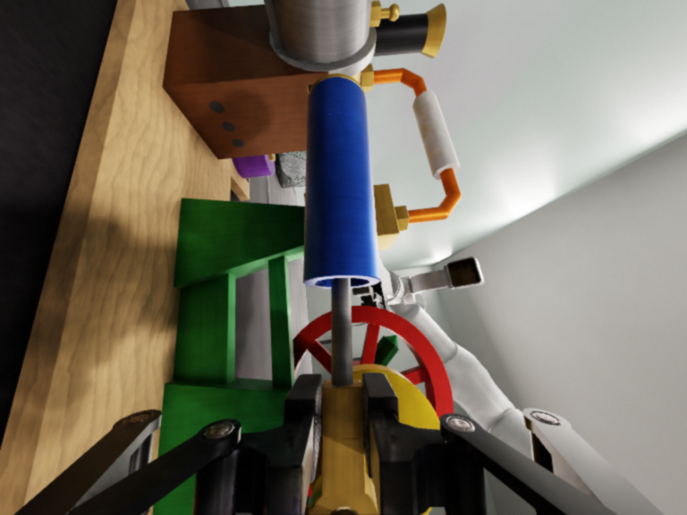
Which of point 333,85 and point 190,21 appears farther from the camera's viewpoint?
point 190,21

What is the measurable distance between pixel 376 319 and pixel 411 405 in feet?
0.181

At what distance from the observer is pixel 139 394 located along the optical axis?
8.4cm

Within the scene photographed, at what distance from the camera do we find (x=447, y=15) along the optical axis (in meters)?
0.562

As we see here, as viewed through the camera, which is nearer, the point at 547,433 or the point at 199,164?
the point at 547,433

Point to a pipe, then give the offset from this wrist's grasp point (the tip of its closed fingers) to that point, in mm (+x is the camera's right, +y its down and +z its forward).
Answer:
(432, 130), offset (57, -128, 69)

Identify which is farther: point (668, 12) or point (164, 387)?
point (668, 12)

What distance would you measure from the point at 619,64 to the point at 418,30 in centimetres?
118.9

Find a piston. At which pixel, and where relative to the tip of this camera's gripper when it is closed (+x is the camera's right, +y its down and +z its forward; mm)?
(338, 426), offset (-1, 2, -7)

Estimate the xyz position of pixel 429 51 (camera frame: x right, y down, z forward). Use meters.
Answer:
(0.070, -0.168, 0.176)

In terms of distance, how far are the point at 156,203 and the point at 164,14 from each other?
121 mm

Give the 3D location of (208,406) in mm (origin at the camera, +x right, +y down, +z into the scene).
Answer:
(-59, 65, 94)

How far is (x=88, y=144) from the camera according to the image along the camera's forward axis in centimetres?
8.3

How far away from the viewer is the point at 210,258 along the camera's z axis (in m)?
0.113

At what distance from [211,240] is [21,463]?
87 mm

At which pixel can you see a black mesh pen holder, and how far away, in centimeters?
(282,179), 43.9 centimeters

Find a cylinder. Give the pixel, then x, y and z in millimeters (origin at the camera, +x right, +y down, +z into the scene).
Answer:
[335, 108], at (-3, -58, 85)

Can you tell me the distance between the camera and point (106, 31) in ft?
0.339

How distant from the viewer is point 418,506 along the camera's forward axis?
40mm

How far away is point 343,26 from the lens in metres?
0.109

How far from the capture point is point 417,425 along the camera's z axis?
0.247ft
